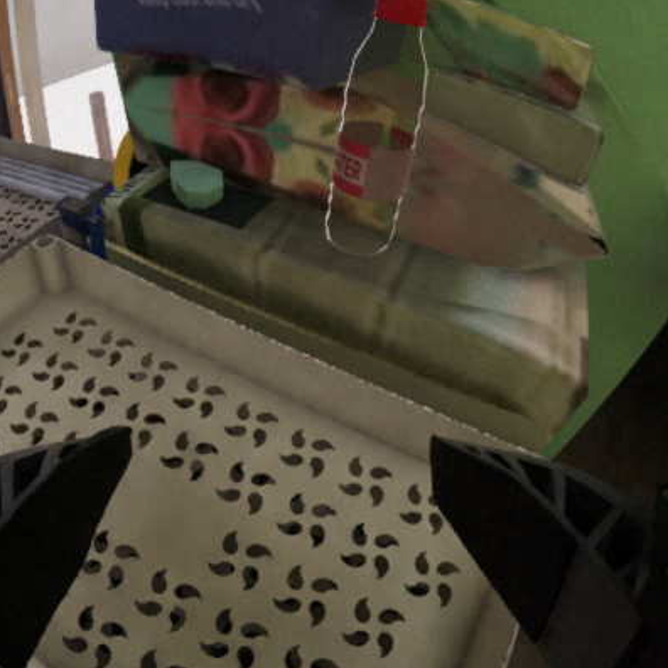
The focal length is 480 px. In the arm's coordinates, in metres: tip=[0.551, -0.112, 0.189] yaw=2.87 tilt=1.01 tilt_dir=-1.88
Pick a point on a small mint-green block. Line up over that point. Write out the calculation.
Small mint-green block: pixel (203, 181)
Spot straight below the gripper: (260, 584)
Gap right in the picture ≈ -0.045 m
Gap up in the picture ≈ 0.221 m
Picture right, in the arm's axes = (cos(yaw), sin(yaw)) = (cos(2.87), sin(2.87)) = (-0.963, 0.268)
Picture up, in the arm's axes = (-sin(yaw), cos(yaw)) = (-0.268, -0.963)
Move = gap right × picture right + gap up × picture up = -0.045 × (-0.963, 0.268) + 0.221 × (-0.268, -0.963) = (-0.016, -0.225) m
New position = tip + move = (0.551, -0.112) + (-0.016, -0.225) = (0.535, -0.337) m
Distance to move = √((-0.016)² + (-0.225)²) = 0.226 m
Lined up to begin with (within 0.02 m)? 0.226 ≥ 0.02, so no
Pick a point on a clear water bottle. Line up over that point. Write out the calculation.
Clear water bottle: pixel (400, 81)
Spot straight below the gripper: (260, 584)
Gap right in the picture ≈ 0.052 m
Gap up in the picture ≈ 0.162 m
Picture right, in the arm's axes = (cos(yaw), sin(yaw)) = (cos(2.87), sin(2.87)) = (-0.963, 0.268)
Picture up, in the arm's axes = (-sin(yaw), cos(yaw)) = (-0.268, -0.963)
Move = gap right × picture right + gap up × picture up = 0.052 × (-0.963, 0.268) + 0.162 × (-0.268, -0.963) = (-0.093, -0.142) m
New position = tip + move = (0.551, -0.112) + (-0.093, -0.142) = (0.458, -0.254) m
Distance to move = √((-0.093)² + (-0.142)²) = 0.170 m
Lined up to begin with (within 0.02 m)? 0.170 ≥ 0.02, so no
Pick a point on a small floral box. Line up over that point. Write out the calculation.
Small floral box: pixel (500, 36)
Spot straight below the gripper: (260, 584)
Gap right in the picture ≈ 0.111 m
Gap up in the picture ≈ 0.197 m
Picture right, in the arm's axes = (cos(yaw), sin(yaw)) = (cos(2.87), sin(2.87)) = (-0.963, 0.268)
Picture up, in the arm's axes = (-sin(yaw), cos(yaw)) = (-0.268, -0.963)
Move = gap right × picture right + gap up × picture up = 0.111 × (-0.963, 0.268) + 0.197 × (-0.268, -0.963) = (-0.160, -0.160) m
New position = tip + move = (0.551, -0.112) + (-0.160, -0.160) = (0.391, -0.272) m
Distance to move = √((-0.160)² + (-0.160)²) = 0.226 m
Lined up to begin with (within 0.02 m)? 0.226 ≥ 0.02, so no
